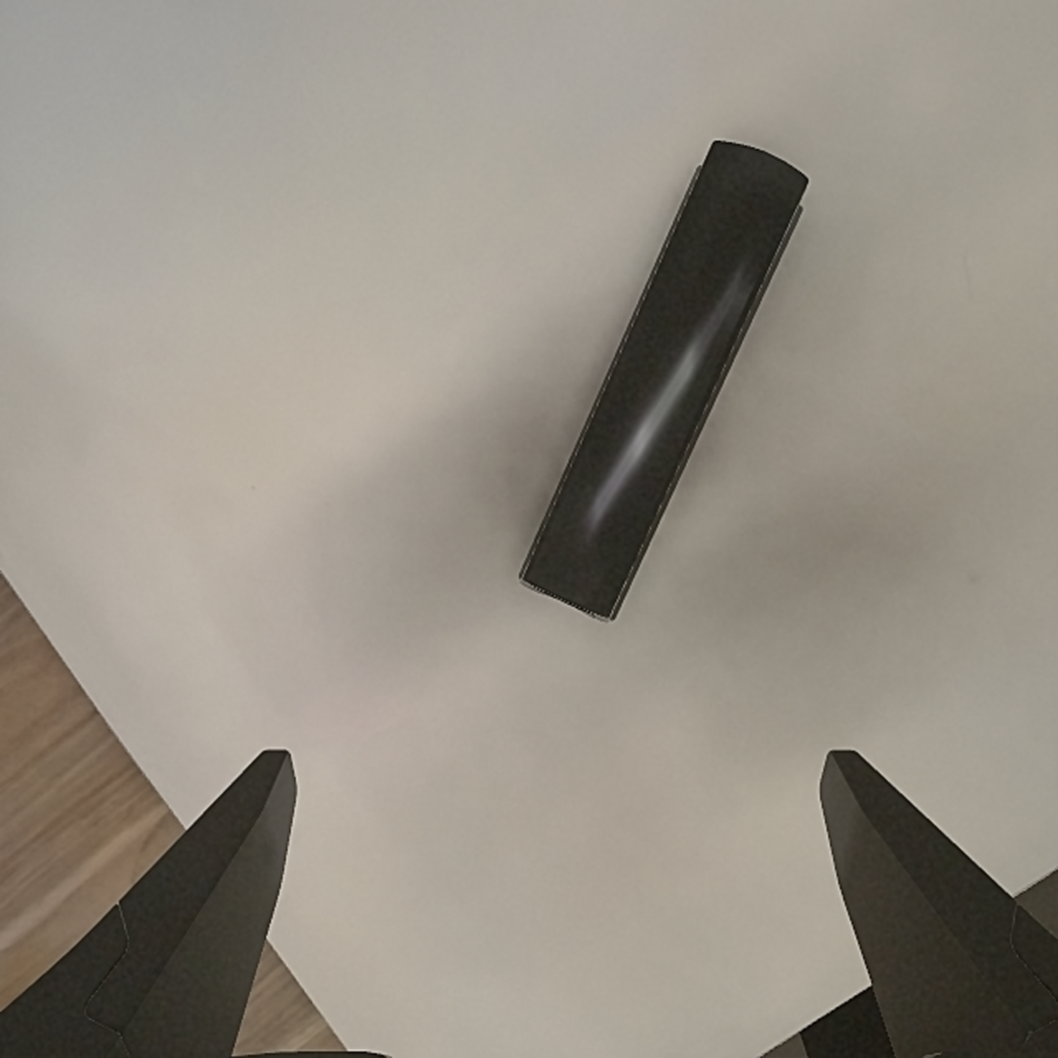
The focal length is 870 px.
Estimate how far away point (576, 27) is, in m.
0.300
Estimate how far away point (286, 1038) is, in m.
0.349
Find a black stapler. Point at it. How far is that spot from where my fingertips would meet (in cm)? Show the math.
Where the fingertips would meet: at (558, 771), depth ≈ 14.3 cm
Black stapler: at (624, 420), depth ≈ 25.8 cm
Ahead = object depth - fingertip depth = 25.8 - 14.3 = 11.5 cm
Right of the fingertips ≈ 2.3 cm
Down from the fingertips ≈ -7.2 cm
Straight-line distance = sqrt(ahead^2 + right^2 + down^2) = sqrt(11.5^2 + 2.3^2 + (-7.2)^2) = 13.8 cm
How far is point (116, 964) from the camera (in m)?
0.100
